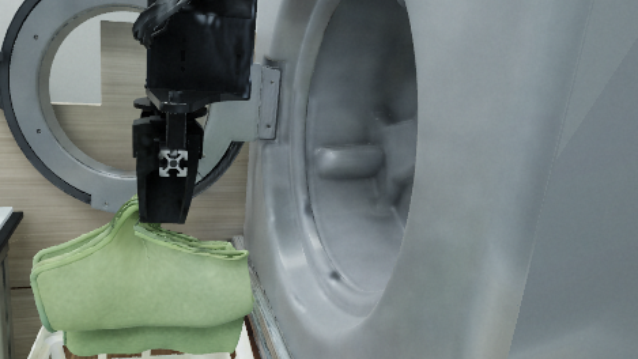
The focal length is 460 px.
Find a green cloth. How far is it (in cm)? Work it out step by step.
Pixel: (136, 293)
Opposite edges: (30, 275), (248, 273)
Apparent size = sqrt((248 - 30)**2 + (275 - 273)**2) = 218 px
Physical size ~ 10.3 cm
Depth = focal length * physical size / apparent size = 460 * 10.3 / 218 = 21.7 cm
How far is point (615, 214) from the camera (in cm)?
15.5
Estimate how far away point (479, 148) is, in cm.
15.6
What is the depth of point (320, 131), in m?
0.436
